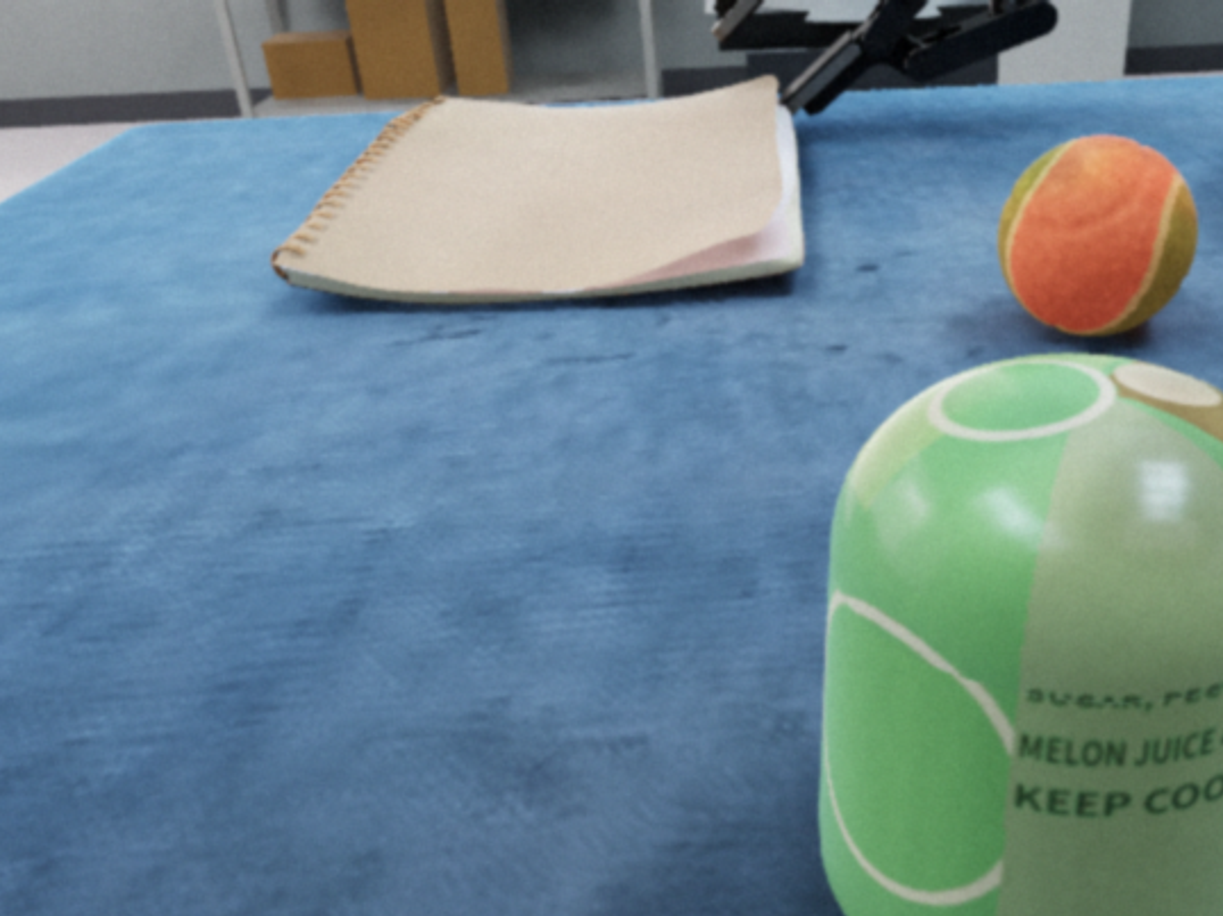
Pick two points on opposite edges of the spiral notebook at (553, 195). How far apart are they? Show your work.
True span: about 14.5 cm
Opposite edges: (311, 212), (800, 178)
Span in the image = sqrt((800 - 311)^2 + (212 - 178)^2) = 490 px
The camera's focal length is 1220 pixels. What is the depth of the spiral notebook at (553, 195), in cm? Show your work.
Distance from the camera = focal length * true span / span in the image = 1220 * 14.5 / 490 = 36.1 cm
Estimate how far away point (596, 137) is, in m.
0.430
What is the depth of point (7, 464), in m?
0.259
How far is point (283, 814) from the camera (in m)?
0.165
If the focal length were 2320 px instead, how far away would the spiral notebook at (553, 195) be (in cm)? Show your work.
Distance from the camera = focal length * true span / span in the image = 2320 * 14.5 / 490 = 68.7 cm
